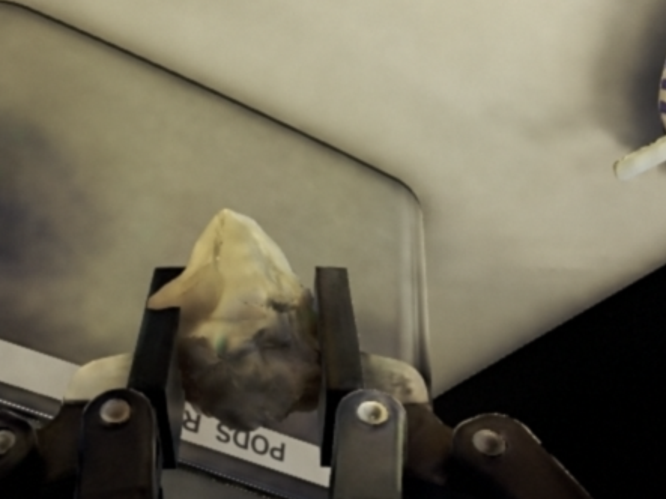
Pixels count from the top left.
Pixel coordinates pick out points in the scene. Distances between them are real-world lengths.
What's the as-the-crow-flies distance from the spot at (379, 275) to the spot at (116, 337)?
roughly 11.8 centimeters

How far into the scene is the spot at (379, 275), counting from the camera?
roughly 30.5 centimeters

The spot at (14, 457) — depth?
roughly 11.6 centimeters

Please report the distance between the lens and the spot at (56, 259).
roughly 22.9 centimeters

